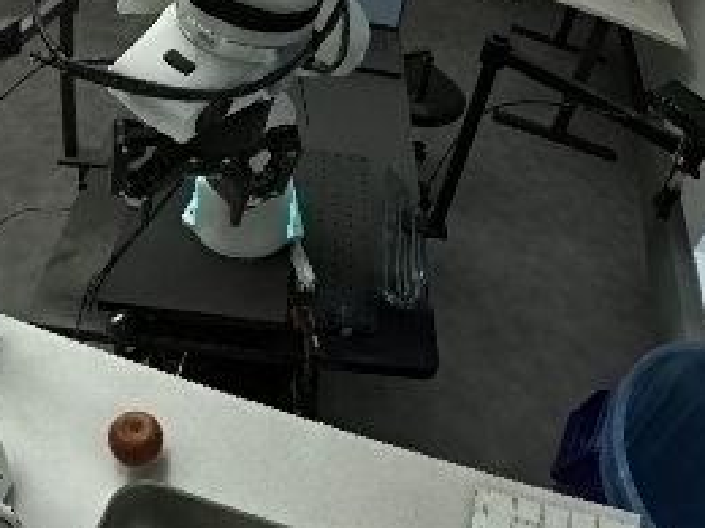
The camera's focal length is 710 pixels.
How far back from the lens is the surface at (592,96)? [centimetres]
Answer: around 95.5 cm
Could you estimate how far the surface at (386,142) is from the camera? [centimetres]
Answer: around 144.0 cm
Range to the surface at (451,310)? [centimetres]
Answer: around 233.6 cm
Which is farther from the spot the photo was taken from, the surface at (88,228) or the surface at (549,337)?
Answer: the surface at (549,337)
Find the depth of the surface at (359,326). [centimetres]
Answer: around 101.9 cm
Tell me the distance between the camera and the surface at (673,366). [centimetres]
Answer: around 113.8 cm
